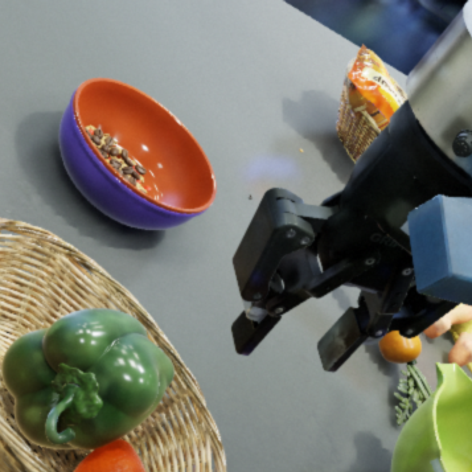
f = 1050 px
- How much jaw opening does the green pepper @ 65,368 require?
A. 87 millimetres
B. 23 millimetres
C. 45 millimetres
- A. 87 millimetres
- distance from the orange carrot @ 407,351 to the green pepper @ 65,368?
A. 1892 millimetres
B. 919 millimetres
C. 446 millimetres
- C. 446 millimetres
